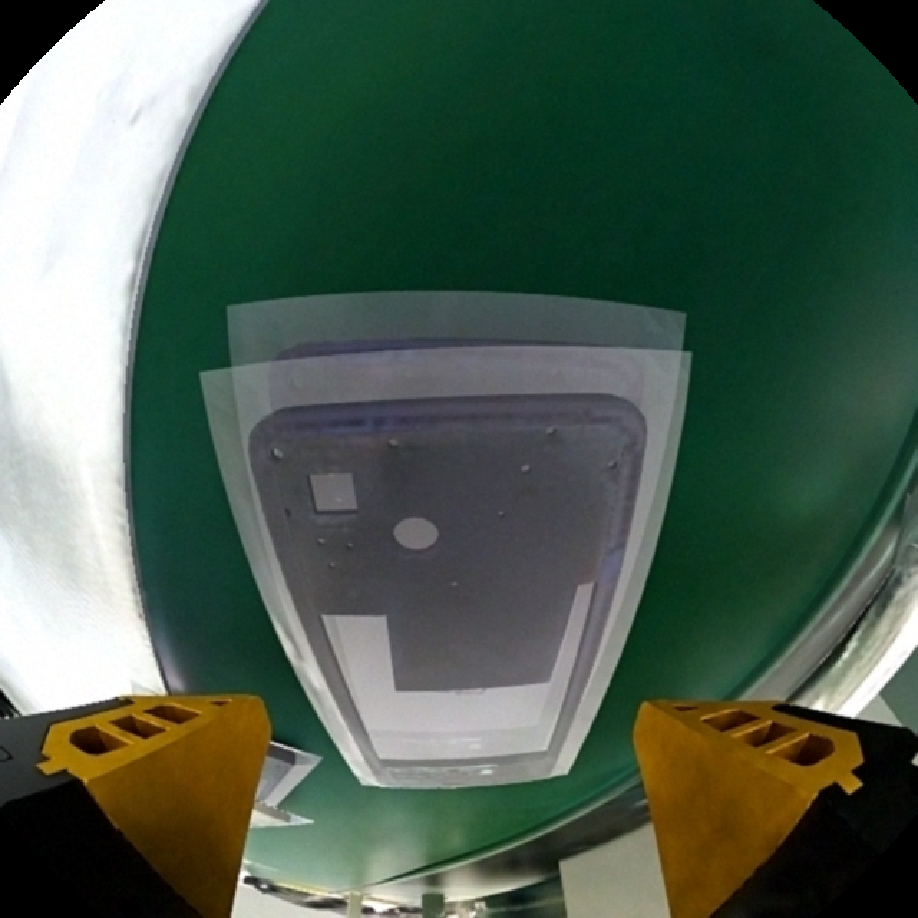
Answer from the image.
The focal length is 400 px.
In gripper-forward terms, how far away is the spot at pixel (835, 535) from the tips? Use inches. 1.1 inches
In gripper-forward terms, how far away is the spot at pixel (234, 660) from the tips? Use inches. 1.3 inches
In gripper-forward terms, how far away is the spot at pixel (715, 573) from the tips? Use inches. 1.1 inches
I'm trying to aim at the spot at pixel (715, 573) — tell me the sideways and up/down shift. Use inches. right by 3.3 inches, up by 1.2 inches
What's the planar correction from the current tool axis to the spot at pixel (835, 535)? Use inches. right by 6.0 inches, up by 1.4 inches
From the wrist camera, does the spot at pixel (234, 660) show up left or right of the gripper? left
